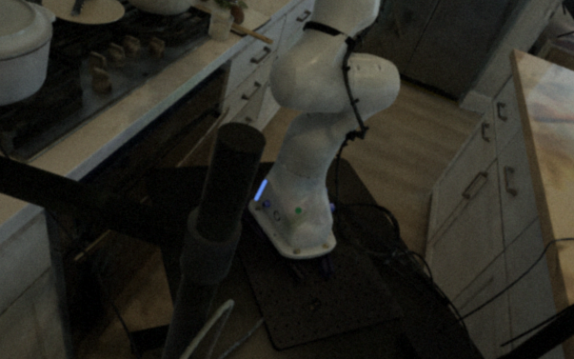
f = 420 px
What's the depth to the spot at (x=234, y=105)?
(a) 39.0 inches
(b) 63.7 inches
(b) 63.7 inches
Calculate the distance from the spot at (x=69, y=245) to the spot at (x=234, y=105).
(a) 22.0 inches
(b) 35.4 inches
(b) 35.4 inches
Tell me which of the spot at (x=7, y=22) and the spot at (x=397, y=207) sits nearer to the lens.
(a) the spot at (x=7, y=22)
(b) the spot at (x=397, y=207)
(a) the spot at (x=7, y=22)
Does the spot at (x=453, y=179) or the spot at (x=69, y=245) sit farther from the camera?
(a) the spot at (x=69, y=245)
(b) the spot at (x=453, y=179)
(b) the spot at (x=453, y=179)
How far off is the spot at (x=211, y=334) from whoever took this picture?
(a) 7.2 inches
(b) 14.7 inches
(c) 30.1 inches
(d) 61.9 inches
(c) 30.1 inches
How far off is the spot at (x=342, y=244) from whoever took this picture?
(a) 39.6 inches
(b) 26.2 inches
(a) 39.6 inches
